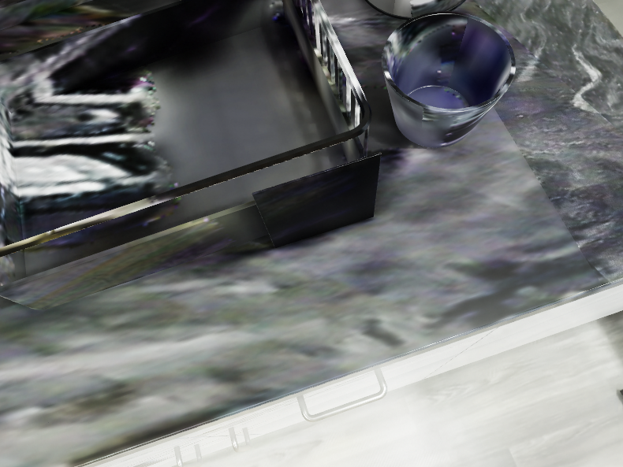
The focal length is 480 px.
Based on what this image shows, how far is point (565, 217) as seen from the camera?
0.49 meters

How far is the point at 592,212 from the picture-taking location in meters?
0.49

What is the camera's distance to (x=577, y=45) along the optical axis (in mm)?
571

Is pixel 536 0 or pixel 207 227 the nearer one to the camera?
pixel 207 227

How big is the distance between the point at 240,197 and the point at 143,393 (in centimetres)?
22.2

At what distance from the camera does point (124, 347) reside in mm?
474

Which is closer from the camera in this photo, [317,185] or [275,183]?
[317,185]

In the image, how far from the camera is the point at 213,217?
43.8 centimetres

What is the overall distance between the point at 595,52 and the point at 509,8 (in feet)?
0.37

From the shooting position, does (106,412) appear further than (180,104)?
No

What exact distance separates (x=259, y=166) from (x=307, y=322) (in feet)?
0.56

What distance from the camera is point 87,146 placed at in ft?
1.85

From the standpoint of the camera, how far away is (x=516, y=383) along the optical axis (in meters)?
1.24

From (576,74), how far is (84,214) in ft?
1.90

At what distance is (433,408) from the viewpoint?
1.23 m

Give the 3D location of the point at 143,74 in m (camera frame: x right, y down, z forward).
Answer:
(-0.212, -0.200, 0.596)

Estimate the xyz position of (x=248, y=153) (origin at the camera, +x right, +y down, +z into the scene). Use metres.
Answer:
(-0.072, -0.090, 0.541)

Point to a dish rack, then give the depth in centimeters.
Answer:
[183,120], 56.5 centimeters
